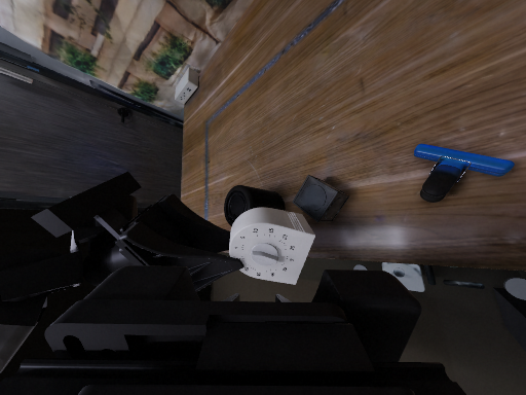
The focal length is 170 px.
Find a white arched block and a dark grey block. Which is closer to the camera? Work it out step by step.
White arched block: at (275, 230), depth ~ 18.0 cm
Dark grey block: at (317, 190), depth ~ 25.6 cm
Compare the depths: 18.0 < 25.6
Closer to the camera: white arched block
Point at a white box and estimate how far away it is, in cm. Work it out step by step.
Pixel: (191, 75)
Opposite edges: (177, 101), (197, 72)
Apparent span = sqrt((197 - 177)**2 + (101 - 72)**2) = 35 px
True span ~ 15.4 cm
Depth = focal length * true span / apparent span = 170 * 15.4 / 35 = 74.8 cm
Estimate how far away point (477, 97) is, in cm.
19.4
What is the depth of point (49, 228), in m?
0.155
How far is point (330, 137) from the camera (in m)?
0.307
